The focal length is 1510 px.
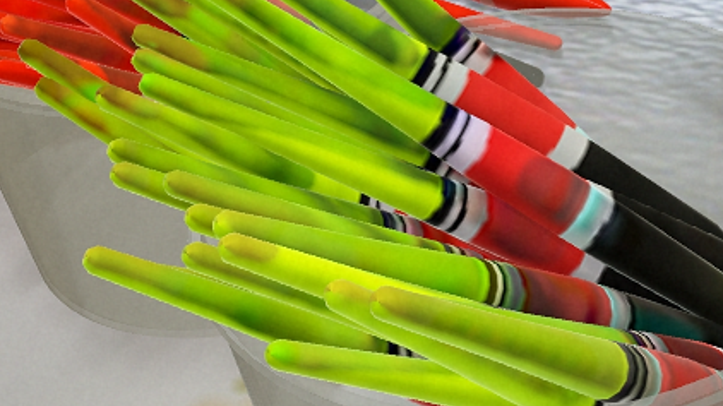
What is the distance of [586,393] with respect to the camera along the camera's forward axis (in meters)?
0.190

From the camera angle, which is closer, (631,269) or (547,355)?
(547,355)

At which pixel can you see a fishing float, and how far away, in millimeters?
[511,161], 240 millimeters

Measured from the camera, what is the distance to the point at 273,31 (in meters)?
0.236

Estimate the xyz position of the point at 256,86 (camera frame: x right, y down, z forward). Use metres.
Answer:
(-0.017, -0.019, 0.244)

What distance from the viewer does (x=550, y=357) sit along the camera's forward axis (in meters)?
0.180

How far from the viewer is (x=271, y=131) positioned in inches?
9.09

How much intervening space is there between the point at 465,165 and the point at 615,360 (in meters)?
0.059

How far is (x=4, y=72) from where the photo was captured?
261 millimetres

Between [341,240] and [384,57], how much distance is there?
2.55 inches

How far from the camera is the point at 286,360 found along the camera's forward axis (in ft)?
0.590

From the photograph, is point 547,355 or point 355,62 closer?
point 547,355

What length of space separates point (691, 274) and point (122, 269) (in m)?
0.097

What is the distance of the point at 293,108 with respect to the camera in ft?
0.807

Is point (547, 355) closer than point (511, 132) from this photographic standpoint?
Yes

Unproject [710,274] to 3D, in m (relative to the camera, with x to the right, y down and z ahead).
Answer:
(0.057, 0.012, 0.247)

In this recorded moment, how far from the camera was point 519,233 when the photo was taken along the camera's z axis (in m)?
0.244
